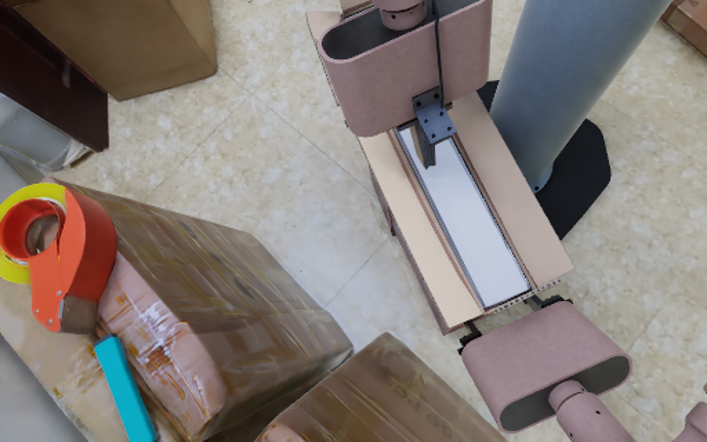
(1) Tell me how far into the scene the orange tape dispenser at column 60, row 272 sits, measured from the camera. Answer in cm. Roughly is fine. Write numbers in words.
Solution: fifty-four centimetres
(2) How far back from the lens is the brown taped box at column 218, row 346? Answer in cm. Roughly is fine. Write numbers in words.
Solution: sixty centimetres
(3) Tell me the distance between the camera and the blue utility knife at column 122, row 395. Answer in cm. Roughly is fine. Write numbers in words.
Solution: fifty-four centimetres
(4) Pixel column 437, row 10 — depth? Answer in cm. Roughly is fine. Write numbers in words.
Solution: thirty-seven centimetres
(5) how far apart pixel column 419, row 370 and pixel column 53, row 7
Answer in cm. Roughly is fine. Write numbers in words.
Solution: one hundred eighteen centimetres
